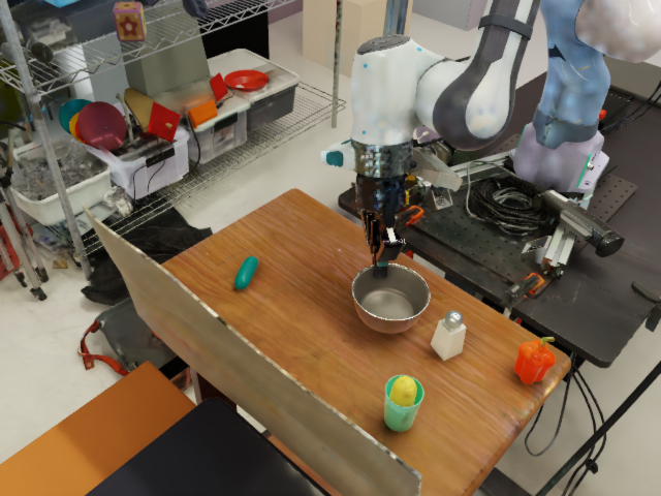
Camera-wise, the coiled cable at column 521, row 199 or the cardboard panel at column 155, row 295, which is closer?
Answer: The cardboard panel
What's the z-distance of the white salt shaker at column 449, row 341 from the camera?
Answer: Approx. 0.847 m
Which has the lower depth value, pixel column 179, row 205 or pixel column 659, row 313?
Answer: Pixel column 659, row 313
Please give distance of the white salt shaker at column 449, row 341 from the coiled cable at column 521, row 199.
Answer: Approx. 0.485 m
Am I right that the silver metal bowl at column 404, row 287 is closer to the camera than pixel column 501, row 24, or not? Return a boolean.
Answer: False
